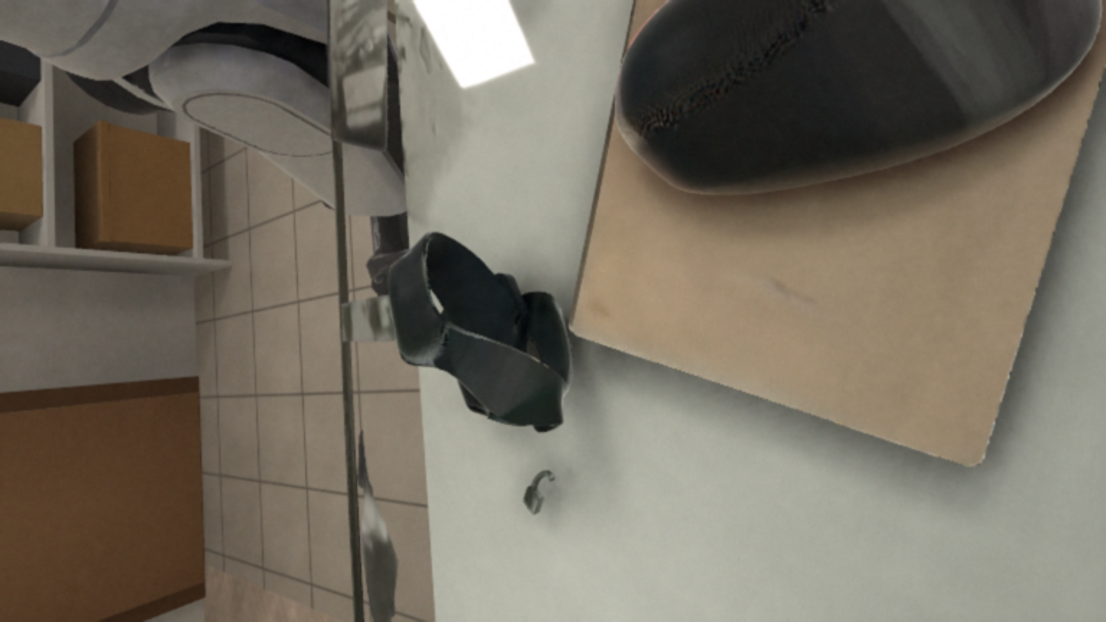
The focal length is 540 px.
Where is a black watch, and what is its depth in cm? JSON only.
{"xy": [496, 330], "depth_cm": 20.8}
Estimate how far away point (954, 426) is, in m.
0.125
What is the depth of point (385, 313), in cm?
26.4
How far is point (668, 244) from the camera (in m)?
0.166
